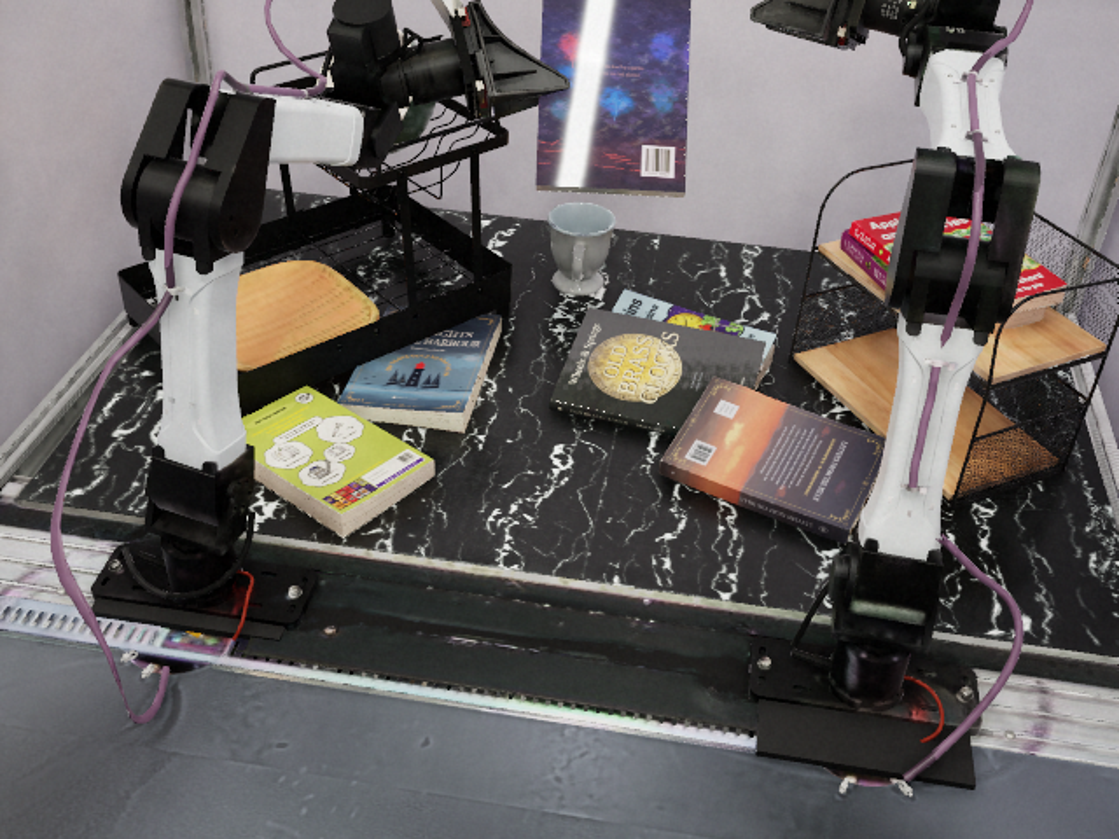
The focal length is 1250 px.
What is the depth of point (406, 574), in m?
1.22
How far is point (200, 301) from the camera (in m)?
1.01
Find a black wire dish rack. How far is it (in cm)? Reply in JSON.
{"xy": [427, 320], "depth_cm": 148.2}
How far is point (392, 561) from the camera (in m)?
1.24
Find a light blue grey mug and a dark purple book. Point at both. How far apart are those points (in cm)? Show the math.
Light blue grey mug: pixel (586, 228), depth ≈ 163.8 cm
Dark purple book: pixel (602, 51), depth ≈ 125.3 cm
Gap across the image ≈ 11.8 cm
Depth gap = 163.8 - 125.3 = 38.5 cm
Straight-line distance = √(gap across the image² + depth gap²) = √(11.8² + 38.5²) = 40.3 cm
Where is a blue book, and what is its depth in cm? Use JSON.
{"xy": [401, 390], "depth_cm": 141.0}
